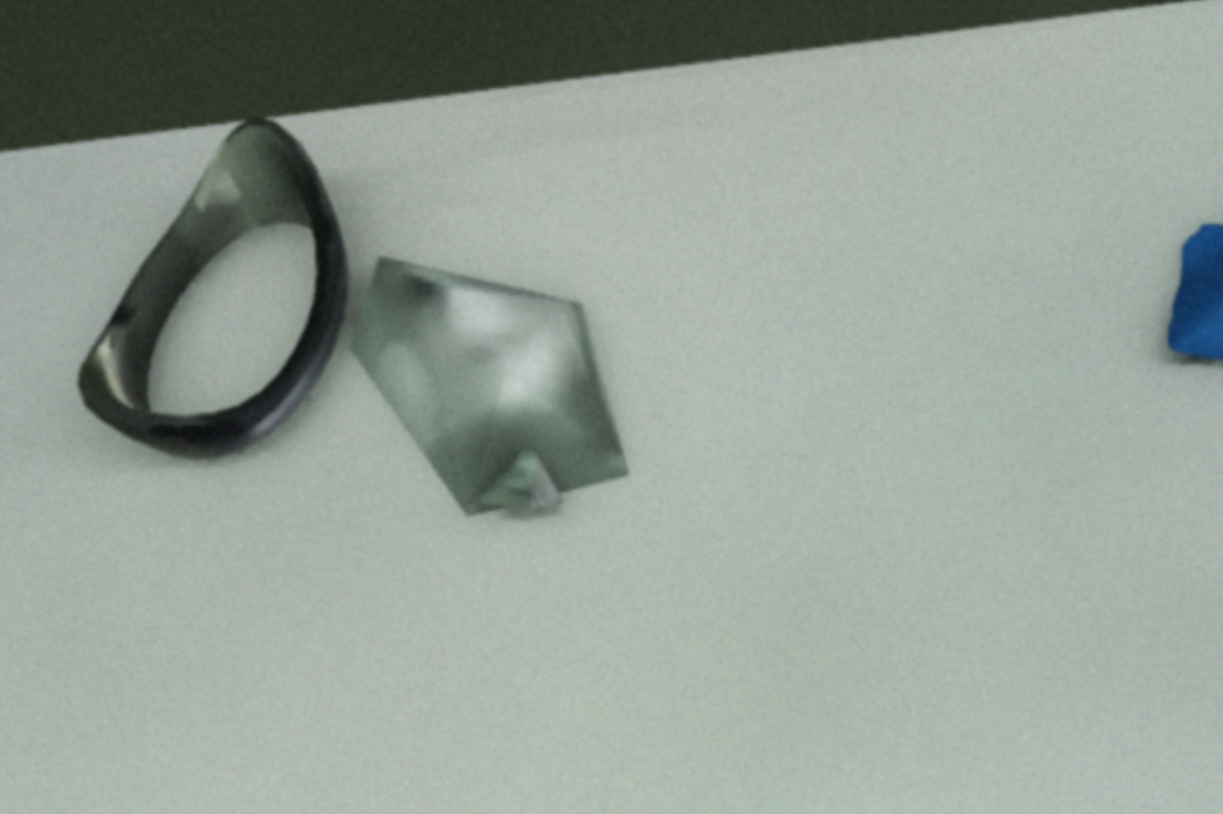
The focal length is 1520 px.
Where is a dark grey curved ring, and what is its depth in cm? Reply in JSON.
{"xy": [271, 192], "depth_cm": 83.5}
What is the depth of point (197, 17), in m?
1.838
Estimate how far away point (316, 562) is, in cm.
80.5
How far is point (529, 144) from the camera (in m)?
0.863
